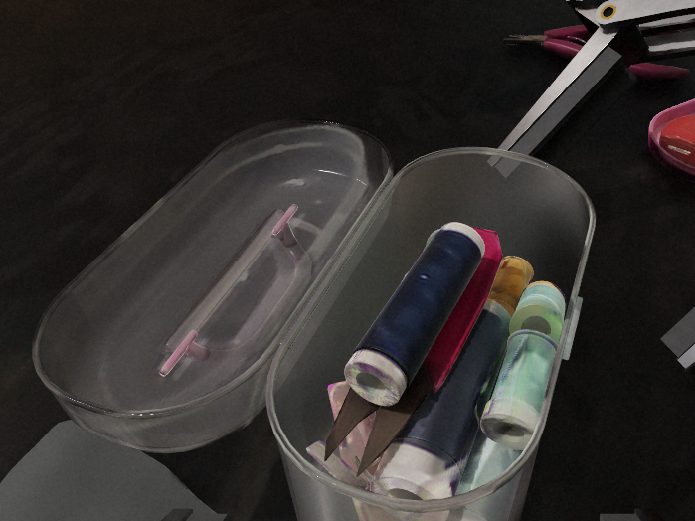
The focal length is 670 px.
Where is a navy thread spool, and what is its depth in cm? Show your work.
Location: (459, 256)
Endpoints: (391, 297), (442, 327)
Size in pixels = √((442 − 391)² + (327 − 297)²) = 59 px
True size ≈ 1.6 cm
Distance = focal length × true size ÷ size in pixels = 670 × 1.6 ÷ 59 = 18.2 cm
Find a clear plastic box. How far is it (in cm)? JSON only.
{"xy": [253, 263], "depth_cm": 21.6}
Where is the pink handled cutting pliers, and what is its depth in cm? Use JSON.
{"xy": [560, 44], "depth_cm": 40.1}
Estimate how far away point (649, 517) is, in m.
0.136
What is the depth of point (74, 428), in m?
0.202
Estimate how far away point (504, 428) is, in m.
0.184
